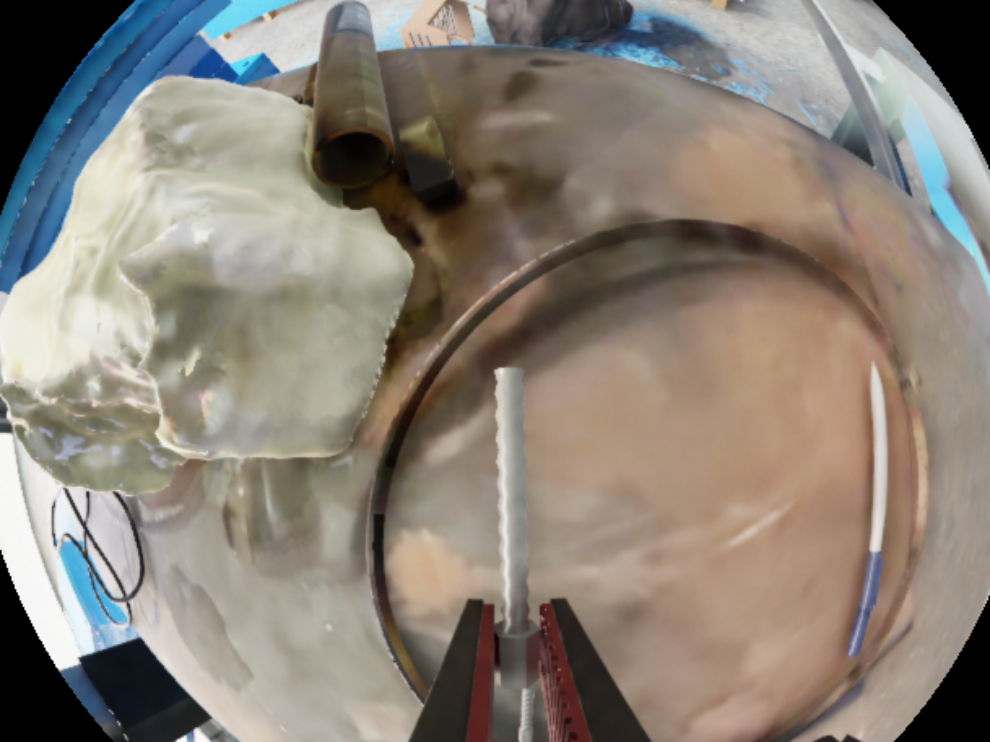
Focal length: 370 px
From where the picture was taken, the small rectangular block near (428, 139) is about 17 cm away.
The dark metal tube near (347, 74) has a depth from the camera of 15 cm.
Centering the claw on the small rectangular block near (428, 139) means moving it 5 cm to the left and 22 cm up.
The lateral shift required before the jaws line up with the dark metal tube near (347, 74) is 10 cm to the left.
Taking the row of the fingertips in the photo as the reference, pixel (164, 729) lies below it.
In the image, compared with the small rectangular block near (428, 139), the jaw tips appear lower.
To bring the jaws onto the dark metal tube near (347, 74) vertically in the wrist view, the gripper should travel 26 cm up.
